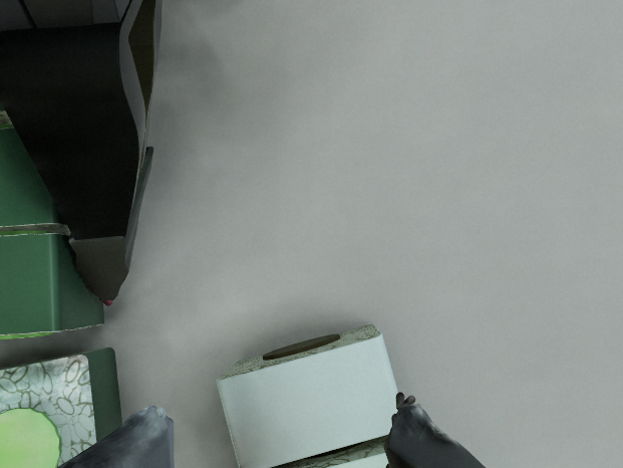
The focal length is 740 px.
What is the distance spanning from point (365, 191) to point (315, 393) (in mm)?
61

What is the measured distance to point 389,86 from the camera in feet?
0.642

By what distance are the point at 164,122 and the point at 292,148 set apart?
35 mm

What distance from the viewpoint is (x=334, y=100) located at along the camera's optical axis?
0.196 meters

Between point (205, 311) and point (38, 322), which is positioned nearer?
point (38, 322)

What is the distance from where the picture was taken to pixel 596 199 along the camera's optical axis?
19.2 cm

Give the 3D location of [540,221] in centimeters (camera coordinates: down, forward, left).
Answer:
(-0.3, 19.2, -6.0)

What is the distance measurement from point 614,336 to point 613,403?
0.017 m

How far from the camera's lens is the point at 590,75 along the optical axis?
0.638 ft

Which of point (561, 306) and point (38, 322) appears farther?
point (561, 306)

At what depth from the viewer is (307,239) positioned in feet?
0.636

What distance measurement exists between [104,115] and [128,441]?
5.4 cm

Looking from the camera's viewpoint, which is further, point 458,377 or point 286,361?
point 458,377

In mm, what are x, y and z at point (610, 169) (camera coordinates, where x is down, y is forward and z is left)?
(-17, 193, -79)

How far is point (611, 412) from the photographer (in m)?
0.189

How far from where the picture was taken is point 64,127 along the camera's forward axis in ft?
0.415

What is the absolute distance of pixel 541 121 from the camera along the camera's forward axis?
7.64 inches
